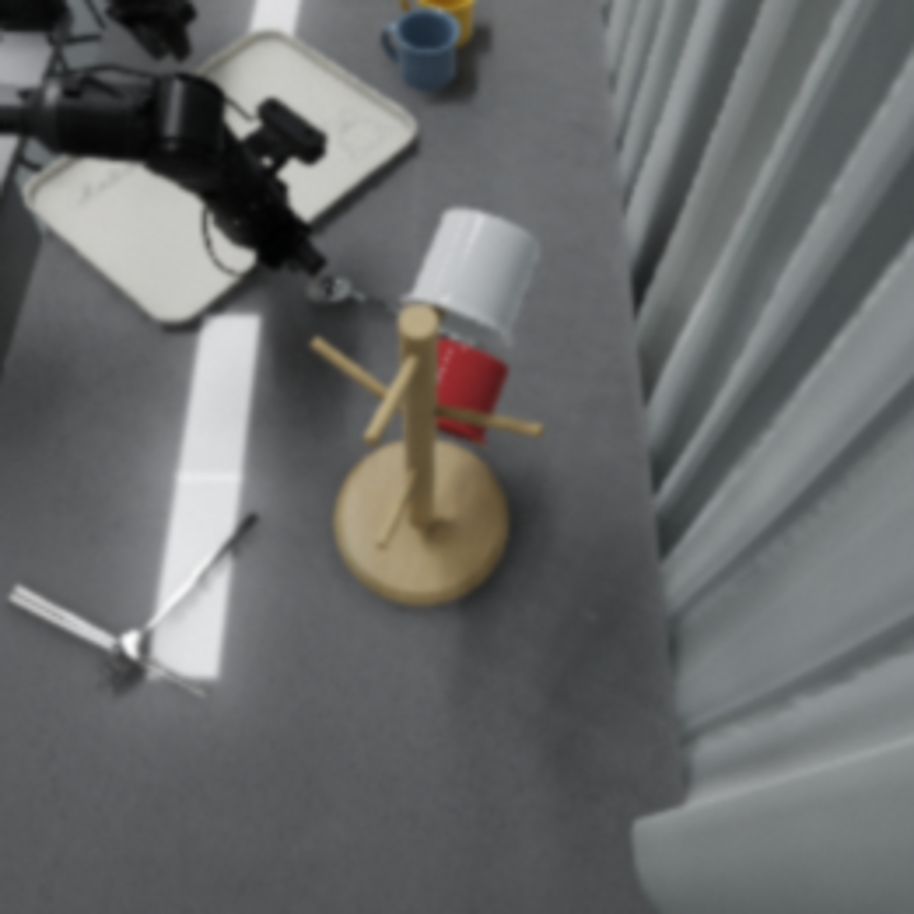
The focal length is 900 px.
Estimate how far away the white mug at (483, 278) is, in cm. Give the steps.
Real size: about 6.4 cm
Opposite edges: (426, 259), (525, 292)
Apparent size = sqrt((525 - 426)^2 + (292 - 259)^2) = 104 px
Distance from the camera = focal length * real size / apparent size = 900 * 6.4 / 104 = 55.4 cm
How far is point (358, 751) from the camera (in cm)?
70.1
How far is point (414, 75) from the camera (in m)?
1.049
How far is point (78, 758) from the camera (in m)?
0.694
